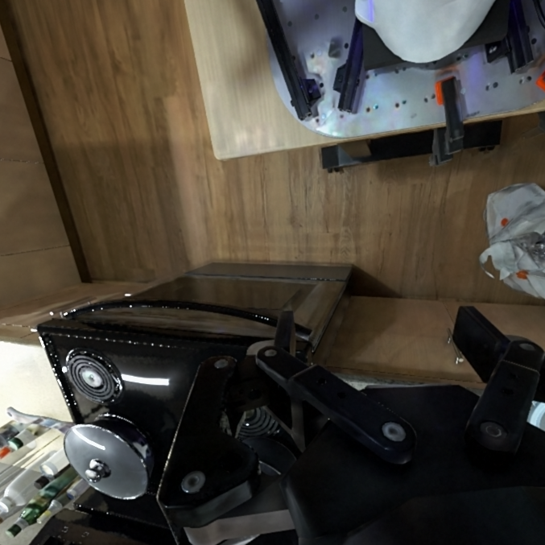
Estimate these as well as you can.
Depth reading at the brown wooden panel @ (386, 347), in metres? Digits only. 0.87
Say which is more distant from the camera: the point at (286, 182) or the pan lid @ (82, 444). point at (286, 182)
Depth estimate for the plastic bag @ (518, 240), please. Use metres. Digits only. 0.96
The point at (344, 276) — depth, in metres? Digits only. 1.26
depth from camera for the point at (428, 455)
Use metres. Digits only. 0.07
